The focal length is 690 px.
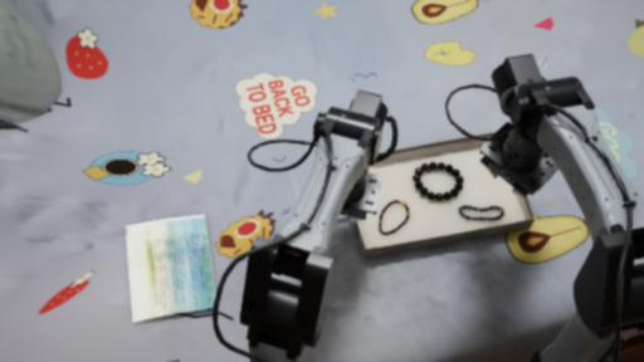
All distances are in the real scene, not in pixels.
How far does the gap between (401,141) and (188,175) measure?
1.351 ft

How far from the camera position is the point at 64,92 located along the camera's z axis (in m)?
1.362

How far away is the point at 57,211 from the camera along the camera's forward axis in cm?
120.9

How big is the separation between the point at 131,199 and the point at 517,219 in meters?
0.691

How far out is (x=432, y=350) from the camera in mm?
1124

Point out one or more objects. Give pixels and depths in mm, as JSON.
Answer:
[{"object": "large black bead bracelet", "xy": [450, 194], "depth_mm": 1229}, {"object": "printed paper sheet", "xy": [170, 258], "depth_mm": 1164}]

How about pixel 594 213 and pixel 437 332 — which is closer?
pixel 594 213

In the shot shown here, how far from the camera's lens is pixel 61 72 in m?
1.391

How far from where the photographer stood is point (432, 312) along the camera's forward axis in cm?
114.4

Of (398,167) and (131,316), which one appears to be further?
(398,167)

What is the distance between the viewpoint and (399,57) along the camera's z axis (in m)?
1.444

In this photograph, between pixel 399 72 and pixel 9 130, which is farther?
pixel 399 72

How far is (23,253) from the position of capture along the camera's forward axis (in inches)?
45.64

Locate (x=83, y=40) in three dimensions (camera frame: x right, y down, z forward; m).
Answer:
(-0.502, -0.296, 1.444)

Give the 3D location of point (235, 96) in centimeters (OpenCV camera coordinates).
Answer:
(-17.5, -17.2, 139.0)

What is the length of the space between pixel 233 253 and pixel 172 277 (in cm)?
11.1

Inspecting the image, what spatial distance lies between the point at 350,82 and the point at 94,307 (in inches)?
26.07

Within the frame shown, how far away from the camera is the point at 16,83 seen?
1.333m
